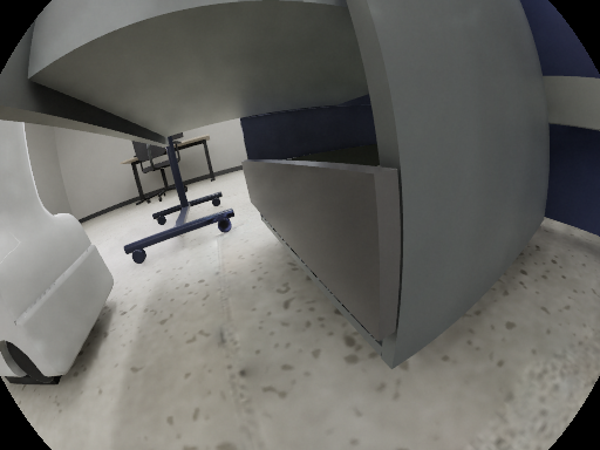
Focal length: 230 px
**how much farther is the spot at column 307, row 61 compared to the spot at column 246, row 39
Use m. Digits only.**
0.089

**how much farther is the spot at column 243, row 76 compared to the spot at column 462, row 297
Use m. Digits only.**
0.054

**how much farther is the spot at column 321, row 395 compared to the drawer near column 325, row 196
Use m. Digits only.**
0.052

**Give me the depth of the spot at column 260, row 128. Use m. Digits only.**
0.637

